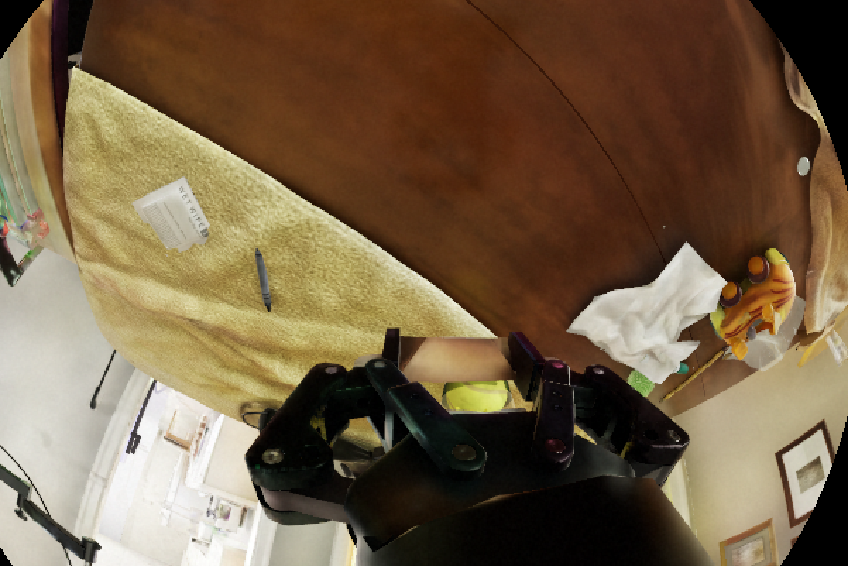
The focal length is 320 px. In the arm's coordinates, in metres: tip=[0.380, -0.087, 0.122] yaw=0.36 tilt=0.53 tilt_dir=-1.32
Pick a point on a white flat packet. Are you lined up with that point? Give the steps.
White flat packet: at (177, 206)
Where the gripper would land: (450, 245)
Gap right in the image ≈ -0.218 m
Gap up in the image ≈ 0.037 m
Image right, in the arm's axes = (cos(yaw), sin(yaw)) = (cos(0.36), sin(0.36)) = (0.936, 0.352)
Image up, in the arm's axes = (-sin(yaw), cos(yaw)) = (-0.352, 0.936)
Move = gap right × image right + gap up × image up = -0.218 × (0.936, 0.352) + 0.037 × (-0.352, 0.936) = (-0.217, -0.042) m
Goal = tip + move = (0.380, -0.087) + (-0.217, -0.042) = (0.163, -0.129) m
Distance to move = √((-0.217)² + (-0.042)²) = 0.221 m
Lined up (within 0.02 m)? 0.221 ≥ 0.02, so no
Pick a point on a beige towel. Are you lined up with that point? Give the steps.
Beige towel: at (250, 350)
Where the gripper would land: (450, 245)
Gap right in the image ≈ -0.210 m
Gap up in the image ≈ -0.157 m
Image right, in the arm's axes = (cos(yaw), sin(yaw)) = (cos(0.36), sin(0.36)) = (0.936, 0.352)
Image up, in the arm's axes = (-sin(yaw), cos(yaw)) = (-0.352, 0.936)
Move = gap right × image right + gap up × image up = -0.210 × (0.936, 0.352) + (-0.157) × (-0.352, 0.936) = (-0.141, -0.221) m
Goal = tip + move = (0.380, -0.087) + (-0.141, -0.221) = (0.239, -0.308) m
Distance to move = √((-0.141)² + (-0.221)²) = 0.262 m
Lined up (within 0.02 m)? 0.262 ≥ 0.02, so no
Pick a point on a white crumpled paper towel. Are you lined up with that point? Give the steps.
White crumpled paper towel: at (655, 325)
Where the gripper would land: (450, 245)
Gap right in the image ≈ 0.224 m
Gap up in the image ≈ -0.052 m
Image right, in the arm's axes = (cos(yaw), sin(yaw)) = (cos(0.36), sin(0.36)) = (0.936, 0.352)
Image up, in the arm's axes = (-sin(yaw), cos(yaw)) = (-0.352, 0.936)
Move = gap right × image right + gap up × image up = 0.224 × (0.936, 0.352) + (-0.052) × (-0.352, 0.936) = (0.228, 0.030) m
Goal = tip + move = (0.380, -0.087) + (0.228, 0.030) = (0.608, -0.057) m
Distance to move = √(0.228² + 0.030²) = 0.230 m
Lined up (within 0.02 m)? 0.230 ≥ 0.02, so no
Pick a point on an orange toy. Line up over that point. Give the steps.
Orange toy: at (756, 311)
Where the gripper would land: (450, 245)
Gap right in the image ≈ 0.324 m
Gap up in the image ≈ 0.016 m (measured in the arm's xy plane; from this camera angle, the point appears below the landing spot)
Image right, in the arm's axes = (cos(yaw), sin(yaw)) = (cos(0.36), sin(0.36)) = (0.936, 0.352)
Image up, in the arm's axes = (-sin(yaw), cos(yaw)) = (-0.352, 0.936)
Move = gap right × image right + gap up × image up = 0.324 × (0.936, 0.352) + 0.016 × (-0.352, 0.936) = (0.298, 0.129) m
Goal = tip + move = (0.380, -0.087) + (0.298, 0.129) = (0.678, 0.042) m
Distance to move = √(0.298² + 0.129²) = 0.325 m
Lined up before the move (within 0.02 m)? 0.325 ≥ 0.02, so no
